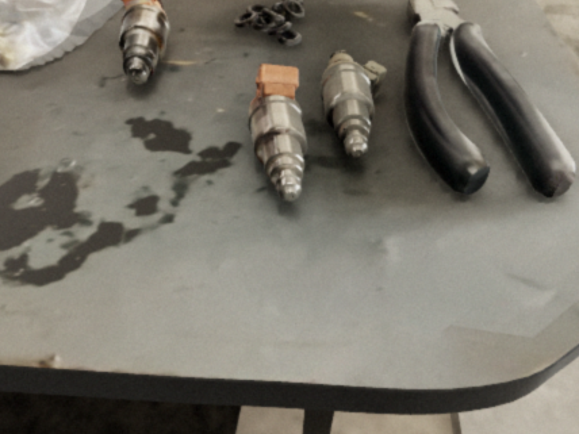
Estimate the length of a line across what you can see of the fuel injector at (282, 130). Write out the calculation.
True span ≈ 2.2 cm
Edges: (251, 135), (304, 128)
Span in the image = √((304 - 251)² + (135 - 128)²) = 53 px
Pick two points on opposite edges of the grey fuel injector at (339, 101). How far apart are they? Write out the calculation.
True span ≈ 2.6 cm
Edges: (321, 97), (374, 110)
Span in the image = √((374 - 321)² + (110 - 97)²) = 55 px
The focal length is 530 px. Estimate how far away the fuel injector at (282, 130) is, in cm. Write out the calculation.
Distance = focal length × true span / span in the image = 530 × 2.2 / 53 = 22.0 cm
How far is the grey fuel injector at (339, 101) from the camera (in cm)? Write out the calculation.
Distance = focal length × true span / span in the image = 530 × 2.6 / 55 = 25.1 cm
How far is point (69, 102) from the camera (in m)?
0.26
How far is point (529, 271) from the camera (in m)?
0.20
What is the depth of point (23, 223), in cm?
20.2
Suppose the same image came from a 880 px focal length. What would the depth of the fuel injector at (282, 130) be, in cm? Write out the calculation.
Distance = focal length × true span / span in the image = 880 × 2.2 / 53 = 36.5 cm
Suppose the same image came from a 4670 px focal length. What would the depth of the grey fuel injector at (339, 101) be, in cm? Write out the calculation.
Distance = focal length × true span / span in the image = 4670 × 2.6 / 55 = 220.8 cm
